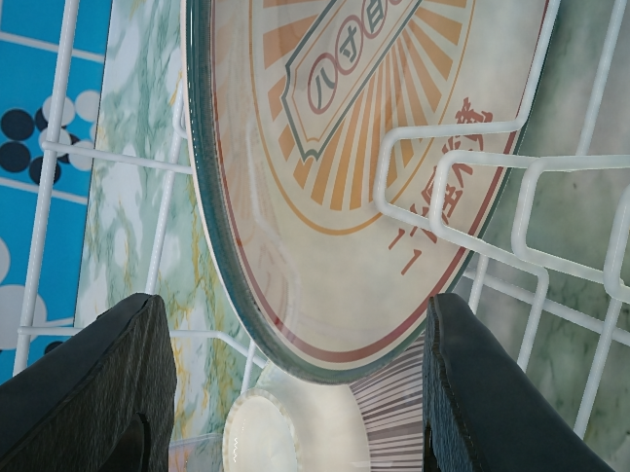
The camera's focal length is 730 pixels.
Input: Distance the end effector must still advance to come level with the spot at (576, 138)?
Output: 168 mm
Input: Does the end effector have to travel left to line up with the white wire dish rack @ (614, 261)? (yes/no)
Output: No
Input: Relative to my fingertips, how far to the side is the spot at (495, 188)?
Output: 52 mm right
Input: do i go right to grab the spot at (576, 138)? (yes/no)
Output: Yes
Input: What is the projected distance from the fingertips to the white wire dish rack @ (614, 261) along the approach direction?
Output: 56 mm
